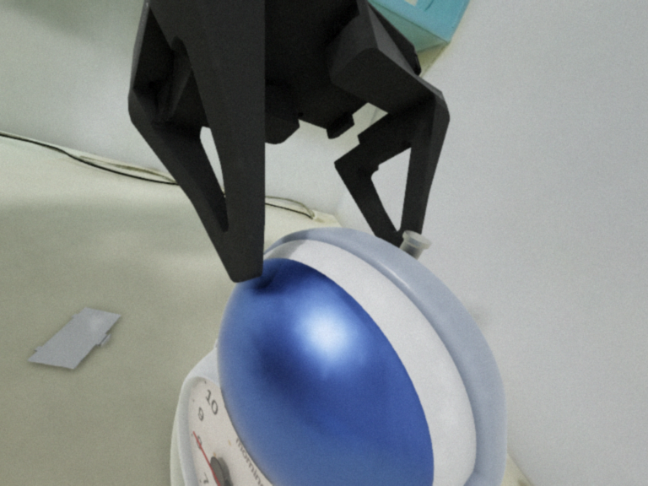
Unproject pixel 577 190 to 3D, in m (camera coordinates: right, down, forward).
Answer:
(0.229, -0.049, 0.263)

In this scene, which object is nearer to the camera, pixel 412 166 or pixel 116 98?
pixel 412 166

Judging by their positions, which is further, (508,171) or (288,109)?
(508,171)

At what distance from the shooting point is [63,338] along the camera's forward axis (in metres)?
0.190

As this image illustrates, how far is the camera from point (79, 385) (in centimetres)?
17.1

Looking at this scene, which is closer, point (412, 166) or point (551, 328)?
point (412, 166)

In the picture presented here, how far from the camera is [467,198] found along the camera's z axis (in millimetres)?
369

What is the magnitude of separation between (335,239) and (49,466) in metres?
0.207

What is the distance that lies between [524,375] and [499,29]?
0.437m

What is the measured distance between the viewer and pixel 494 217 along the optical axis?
329 millimetres

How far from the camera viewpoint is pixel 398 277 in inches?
2.91

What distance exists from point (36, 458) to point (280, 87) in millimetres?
243

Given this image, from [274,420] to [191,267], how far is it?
0.314 metres

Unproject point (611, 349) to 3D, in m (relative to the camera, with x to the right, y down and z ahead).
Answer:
(0.217, 0.082, 0.222)

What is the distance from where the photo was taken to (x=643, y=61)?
242 mm

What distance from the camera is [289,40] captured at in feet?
0.354

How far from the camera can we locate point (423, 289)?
0.238ft
